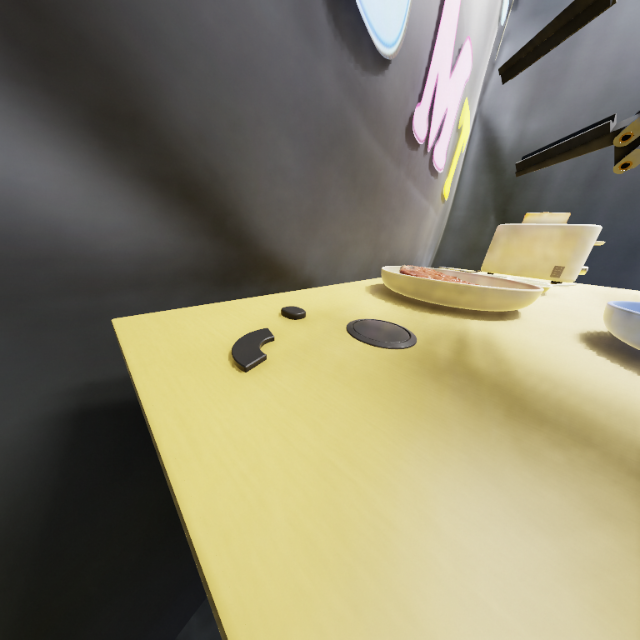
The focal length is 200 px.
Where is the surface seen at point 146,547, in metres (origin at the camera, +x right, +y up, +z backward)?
(-0.257, -0.336, -0.296)

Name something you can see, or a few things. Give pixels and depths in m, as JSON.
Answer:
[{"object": "toast slice", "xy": [532, 217], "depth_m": 0.624}, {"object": "white toaster", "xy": [571, 250], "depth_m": 0.570}, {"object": "beige food plate", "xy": [469, 294], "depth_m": 0.226}]

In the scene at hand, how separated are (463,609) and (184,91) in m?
0.30

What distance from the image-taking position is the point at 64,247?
5.58 inches

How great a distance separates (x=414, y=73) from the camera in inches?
16.18

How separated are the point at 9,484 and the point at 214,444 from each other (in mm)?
253

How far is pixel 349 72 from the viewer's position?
28.0 centimetres

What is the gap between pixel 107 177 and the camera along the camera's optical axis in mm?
144

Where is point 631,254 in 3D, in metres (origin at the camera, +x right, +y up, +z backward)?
(1.487, 0.313, -0.954)

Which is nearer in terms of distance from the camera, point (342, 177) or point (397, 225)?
point (342, 177)

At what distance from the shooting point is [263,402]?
0.290 feet

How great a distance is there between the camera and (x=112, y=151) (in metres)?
0.14

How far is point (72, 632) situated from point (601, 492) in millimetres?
543

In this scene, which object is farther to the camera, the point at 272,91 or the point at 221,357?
the point at 272,91

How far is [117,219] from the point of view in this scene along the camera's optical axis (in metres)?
0.16

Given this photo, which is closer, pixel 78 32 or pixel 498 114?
pixel 78 32

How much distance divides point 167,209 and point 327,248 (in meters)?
0.27

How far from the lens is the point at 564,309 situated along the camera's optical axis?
310 mm
